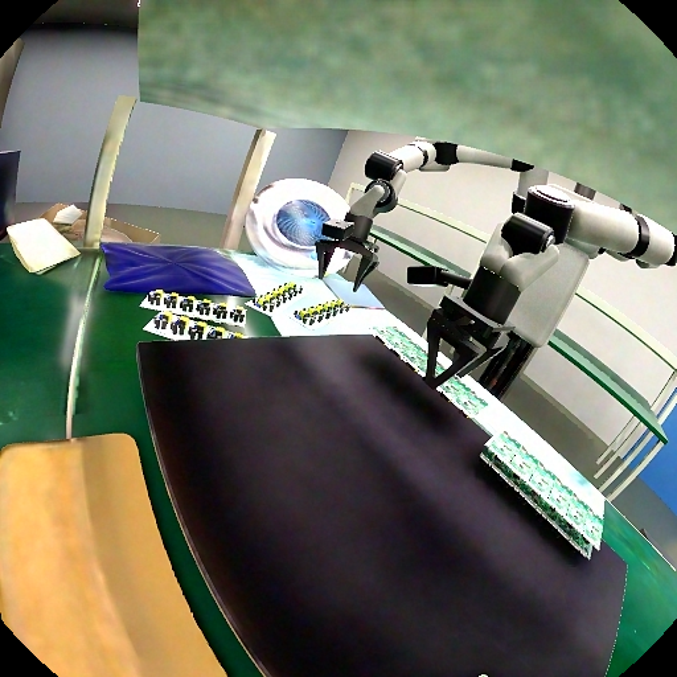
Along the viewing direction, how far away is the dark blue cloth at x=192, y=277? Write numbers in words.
Five hundred seventy-three millimetres
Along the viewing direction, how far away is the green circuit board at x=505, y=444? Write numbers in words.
Two hundred eighty-nine millimetres
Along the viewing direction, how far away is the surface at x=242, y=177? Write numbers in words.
Seven hundred thirty-one millimetres
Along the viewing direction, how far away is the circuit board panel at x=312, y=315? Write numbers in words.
Five hundred ninety-five millimetres
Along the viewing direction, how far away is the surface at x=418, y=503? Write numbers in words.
Two hundred twenty-seven millimetres
